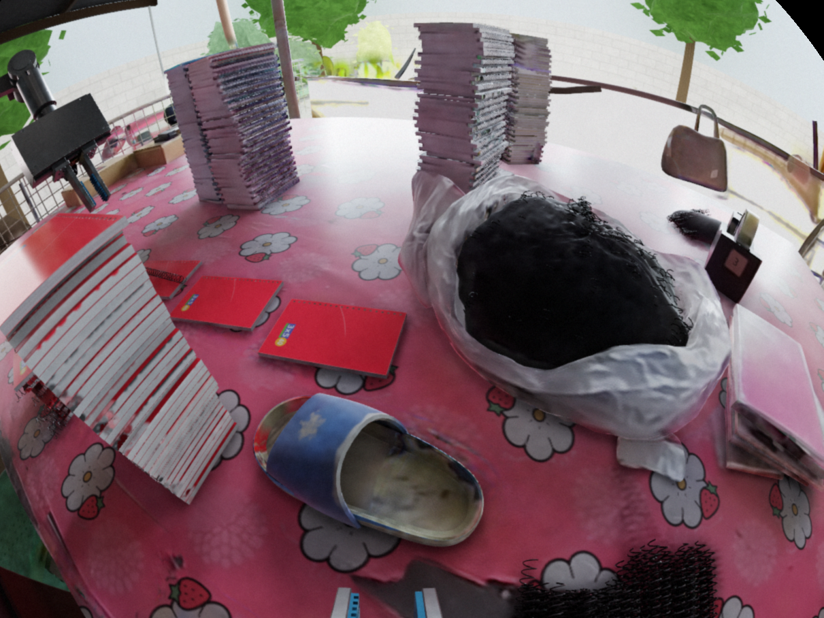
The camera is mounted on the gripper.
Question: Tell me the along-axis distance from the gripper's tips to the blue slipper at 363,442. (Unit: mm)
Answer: approx. 130 millimeters

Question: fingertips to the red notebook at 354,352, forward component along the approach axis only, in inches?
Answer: approx. 7.7 inches

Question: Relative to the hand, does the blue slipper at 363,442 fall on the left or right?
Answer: left

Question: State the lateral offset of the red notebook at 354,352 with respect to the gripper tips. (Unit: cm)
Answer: left: 3.0 centimeters

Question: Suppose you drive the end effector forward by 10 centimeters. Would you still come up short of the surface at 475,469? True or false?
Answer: true

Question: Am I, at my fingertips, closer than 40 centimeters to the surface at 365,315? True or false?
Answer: true

